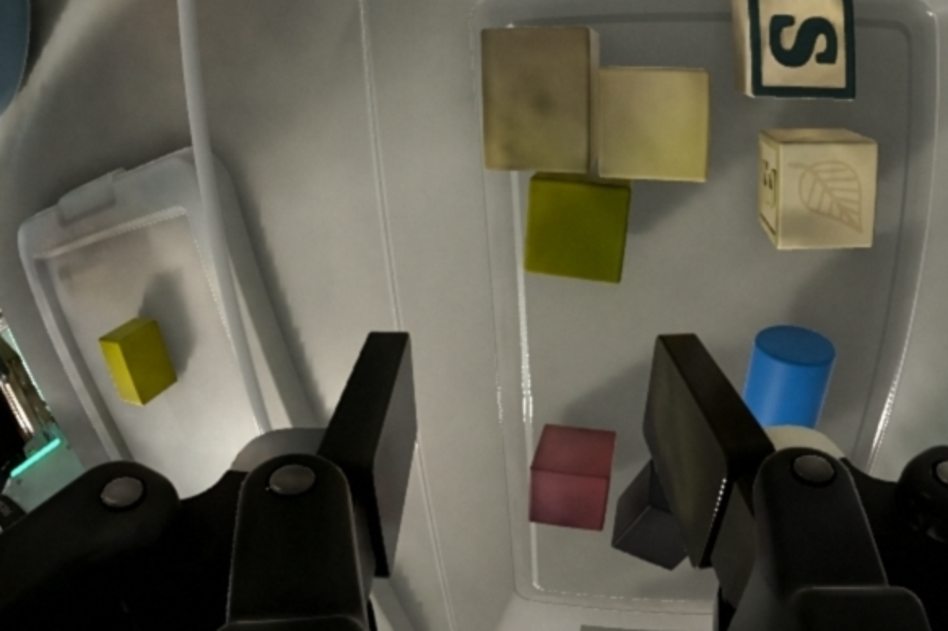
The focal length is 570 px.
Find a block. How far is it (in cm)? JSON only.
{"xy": [820, 44], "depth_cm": 12.5}
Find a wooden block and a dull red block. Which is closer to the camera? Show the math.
Wooden block: pixel (522, 100), depth ~ 15.1 cm
Dull red block: pixel (584, 488), depth ~ 18.5 cm
Compare the depths: 15.1 < 18.5
Closer to the camera: wooden block
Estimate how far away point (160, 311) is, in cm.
26.1
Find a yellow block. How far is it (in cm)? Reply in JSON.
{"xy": [139, 355], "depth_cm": 24.7}
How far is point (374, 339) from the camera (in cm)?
9.2
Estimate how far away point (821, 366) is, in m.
0.15
